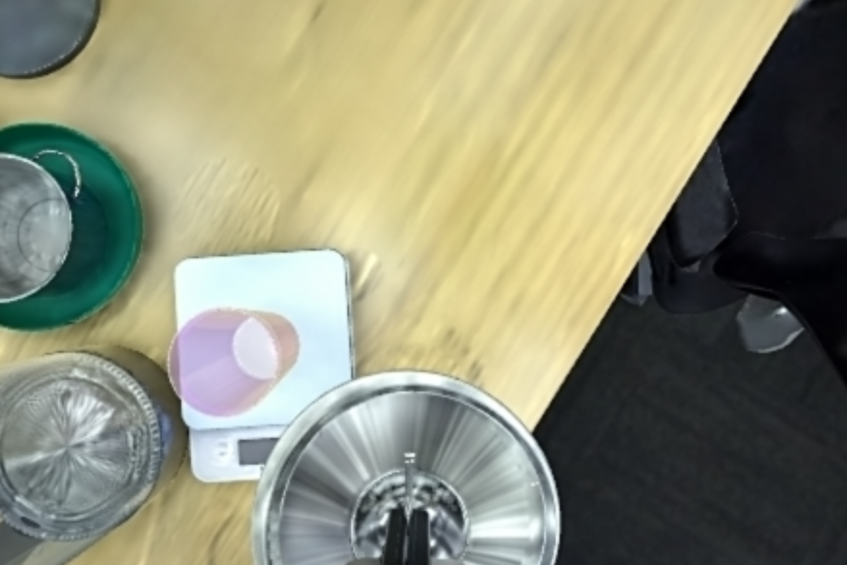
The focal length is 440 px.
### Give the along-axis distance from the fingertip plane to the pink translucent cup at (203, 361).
0.167 m

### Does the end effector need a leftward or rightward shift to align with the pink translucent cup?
Left

